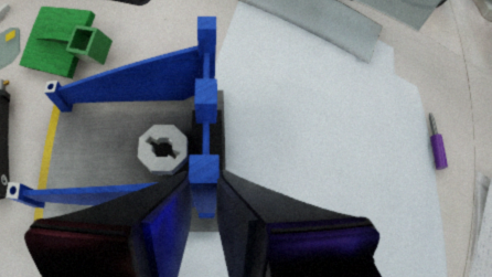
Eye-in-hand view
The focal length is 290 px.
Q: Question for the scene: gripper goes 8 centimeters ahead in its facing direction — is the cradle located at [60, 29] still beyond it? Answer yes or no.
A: Yes.
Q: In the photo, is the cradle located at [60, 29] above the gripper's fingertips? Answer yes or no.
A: Yes.
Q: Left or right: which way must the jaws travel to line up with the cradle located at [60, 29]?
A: Left.
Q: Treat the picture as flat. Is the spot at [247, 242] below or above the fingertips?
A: Below.
